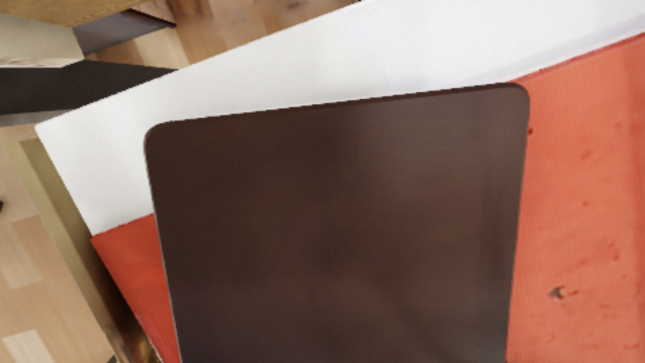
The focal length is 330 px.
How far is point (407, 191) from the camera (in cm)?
6.8
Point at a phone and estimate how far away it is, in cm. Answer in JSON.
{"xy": [342, 318], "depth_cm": 7.5}
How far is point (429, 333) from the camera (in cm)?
7.6
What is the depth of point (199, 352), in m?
0.077
